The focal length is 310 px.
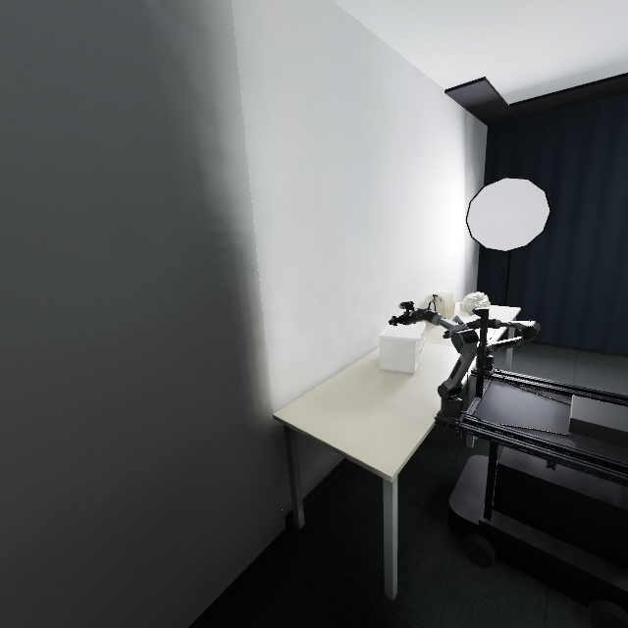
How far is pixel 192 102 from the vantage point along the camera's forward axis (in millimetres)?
1143

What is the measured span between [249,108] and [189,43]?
0.939ft

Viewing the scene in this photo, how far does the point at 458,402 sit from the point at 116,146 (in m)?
1.64

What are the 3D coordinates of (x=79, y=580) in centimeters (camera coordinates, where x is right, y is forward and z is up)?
(-77.8, 104.7, -88.5)

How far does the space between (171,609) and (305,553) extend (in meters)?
0.66

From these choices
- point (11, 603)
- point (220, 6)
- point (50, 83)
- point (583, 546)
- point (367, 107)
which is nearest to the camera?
point (50, 83)

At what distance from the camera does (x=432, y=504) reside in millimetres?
1923

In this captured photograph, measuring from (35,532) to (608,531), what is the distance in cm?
207.5

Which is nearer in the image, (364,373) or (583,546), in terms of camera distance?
(583,546)

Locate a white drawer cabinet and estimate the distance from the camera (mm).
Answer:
[395,348], 1994 mm

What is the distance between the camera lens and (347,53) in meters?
1.76

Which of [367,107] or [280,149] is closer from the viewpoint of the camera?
[280,149]

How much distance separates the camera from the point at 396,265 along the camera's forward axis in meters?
2.52

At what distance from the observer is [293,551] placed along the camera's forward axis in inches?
66.85

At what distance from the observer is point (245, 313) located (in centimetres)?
143.7

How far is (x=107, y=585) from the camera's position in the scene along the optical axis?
1.11 metres

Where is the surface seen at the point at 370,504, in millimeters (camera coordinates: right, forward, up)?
(350, 1952, -1183)

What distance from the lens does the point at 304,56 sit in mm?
1523
